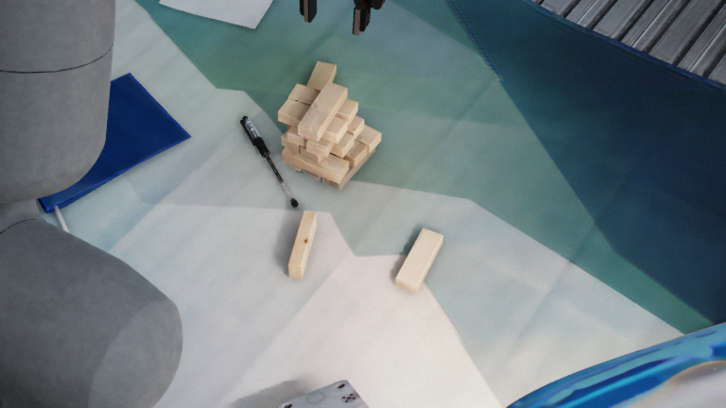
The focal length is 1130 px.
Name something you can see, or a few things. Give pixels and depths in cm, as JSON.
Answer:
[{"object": "wooden block tower", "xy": [340, 184], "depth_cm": 128.4}]

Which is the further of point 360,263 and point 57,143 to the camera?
point 360,263

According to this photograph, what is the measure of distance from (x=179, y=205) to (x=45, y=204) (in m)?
0.15

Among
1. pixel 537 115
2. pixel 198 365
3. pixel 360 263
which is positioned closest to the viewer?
pixel 198 365

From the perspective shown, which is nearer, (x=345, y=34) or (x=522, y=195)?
(x=522, y=195)

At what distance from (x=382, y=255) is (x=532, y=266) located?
6.46 inches

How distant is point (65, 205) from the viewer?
127.1 centimetres

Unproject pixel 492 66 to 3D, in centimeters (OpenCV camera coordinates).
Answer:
(16.3, -17.4, 142.3)

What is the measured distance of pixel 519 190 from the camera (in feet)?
4.25

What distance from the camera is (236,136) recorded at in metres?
1.34

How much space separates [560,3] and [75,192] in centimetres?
68.0

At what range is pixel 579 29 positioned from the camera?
4.815ft

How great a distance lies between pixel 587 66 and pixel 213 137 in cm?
47.9

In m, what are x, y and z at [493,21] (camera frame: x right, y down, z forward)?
(0.172, -0.240, 1.477)

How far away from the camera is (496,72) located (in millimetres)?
1417

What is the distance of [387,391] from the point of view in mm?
1127

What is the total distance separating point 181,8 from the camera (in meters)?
1.48

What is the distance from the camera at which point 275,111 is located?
1.37 metres
